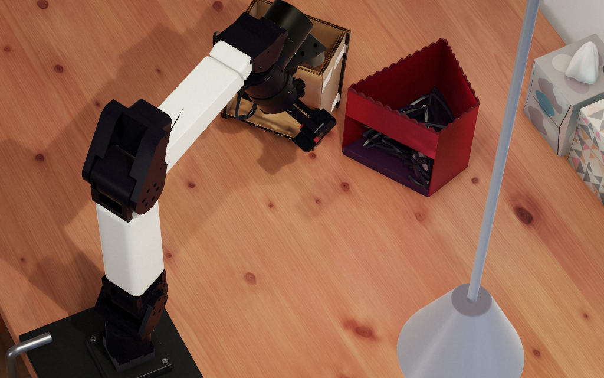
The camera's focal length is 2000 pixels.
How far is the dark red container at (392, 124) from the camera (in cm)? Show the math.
Real span ≈ 19.9 cm
Opposite edges: (381, 70), (442, 187)
Apparent span = √((442 − 381)² + (187 − 70)²) = 132 px
Depth = focal length × real span ÷ apparent span = 2000 × 19.9 ÷ 132 = 301.5 cm
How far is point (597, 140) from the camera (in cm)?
290.3
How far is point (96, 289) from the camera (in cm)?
283.1
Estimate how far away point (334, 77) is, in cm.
294.3
